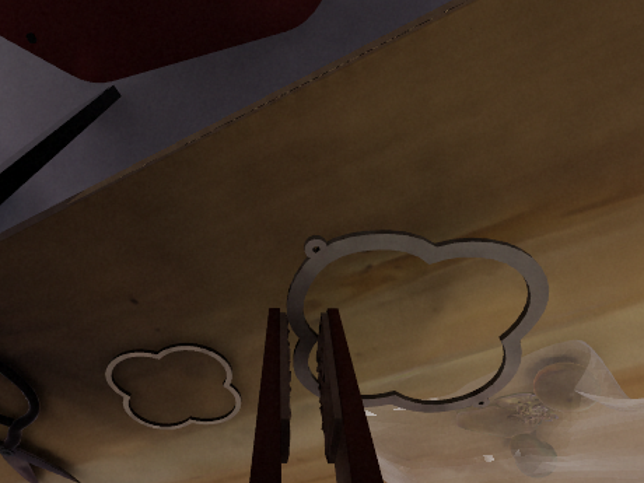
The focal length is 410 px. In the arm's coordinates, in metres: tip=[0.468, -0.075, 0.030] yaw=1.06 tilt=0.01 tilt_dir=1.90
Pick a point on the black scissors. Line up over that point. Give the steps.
Black scissors: pixel (16, 451)
Going straight down, the gripper lands at: (295, 240)
Gap right in the picture ≈ -0.185 m
Gap up in the picture ≈ -0.162 m
Picture right, in the arm's axes = (cos(yaw), sin(yaw)) = (cos(1.06), sin(1.06)) = (0.489, 0.872)
Picture up, in the arm's axes = (-sin(yaw), cos(yaw)) = (-0.872, 0.489)
Move = gap right · picture right + gap up · picture up = -0.185 · (0.489, 0.872) + (-0.162) · (-0.872, 0.489) = (0.051, -0.241) m
Goal = tip + move = (0.468, -0.075) + (0.051, -0.241) = (0.519, -0.316) m
Distance to move = √(0.051² + (-0.241)²) = 0.246 m
Lined up before moving (within 0.02 m)? 0.246 ≥ 0.02, so no
